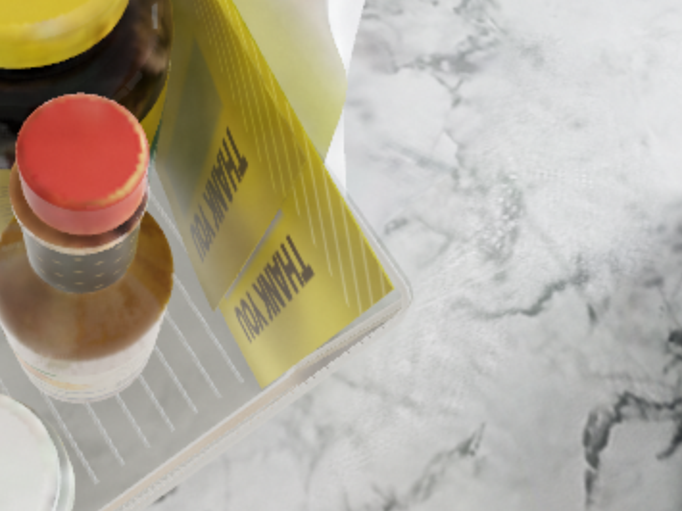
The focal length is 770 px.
**How far away from the viewer does the red capped sauce bottle seen at (58, 289) sit?**
About 7.4 inches.

**What is the distance between the camera and the spot at (121, 221)?**
About 6.0 inches.

**What's the depth to the spot at (81, 292)?**
About 7.4 inches.

